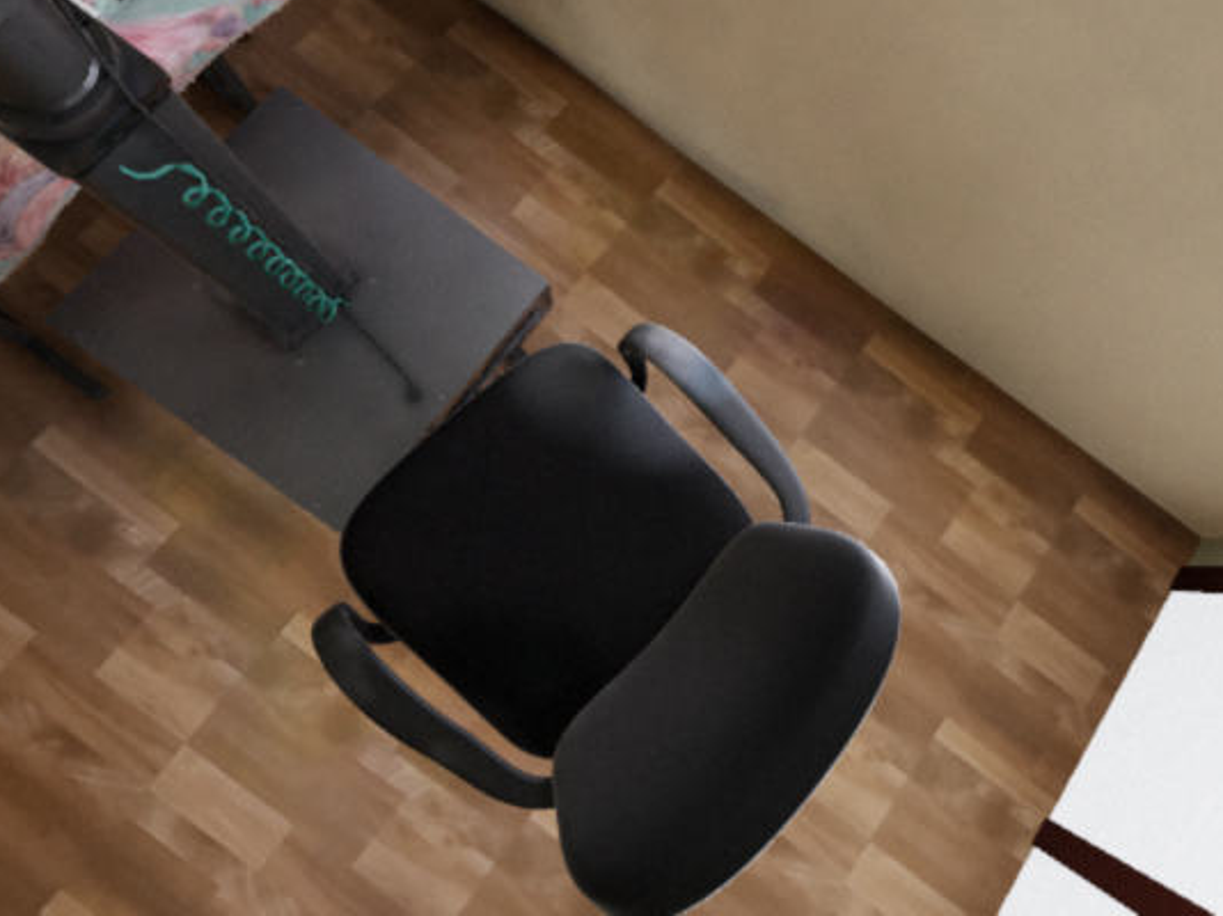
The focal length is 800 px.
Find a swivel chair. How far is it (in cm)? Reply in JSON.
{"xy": [754, 697], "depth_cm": 78.5}
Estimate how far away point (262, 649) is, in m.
1.67
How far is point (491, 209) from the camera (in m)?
1.90
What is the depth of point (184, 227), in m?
0.99
